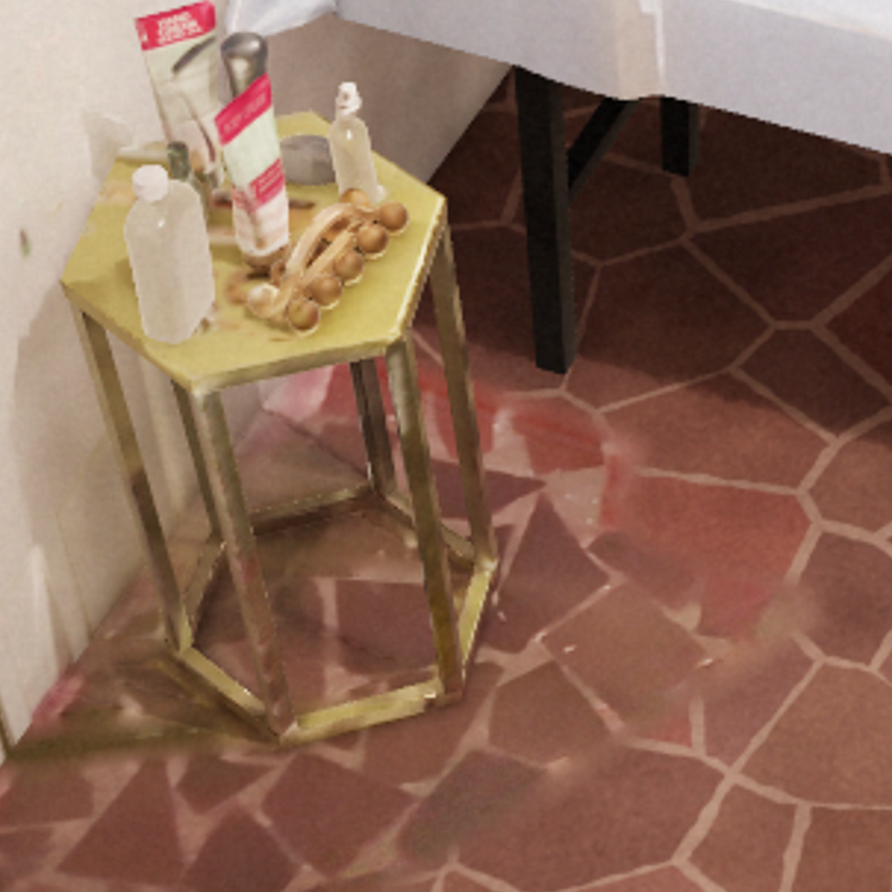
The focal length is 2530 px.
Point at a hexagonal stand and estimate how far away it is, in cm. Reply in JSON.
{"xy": [113, 298], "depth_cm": 231.4}
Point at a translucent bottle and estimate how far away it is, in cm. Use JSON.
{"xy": [178, 254], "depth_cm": 220.0}
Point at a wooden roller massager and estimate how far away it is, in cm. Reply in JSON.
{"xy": [301, 289], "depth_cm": 229.4}
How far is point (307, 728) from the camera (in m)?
2.643
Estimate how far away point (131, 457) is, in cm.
249.7
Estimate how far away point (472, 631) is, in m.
2.732
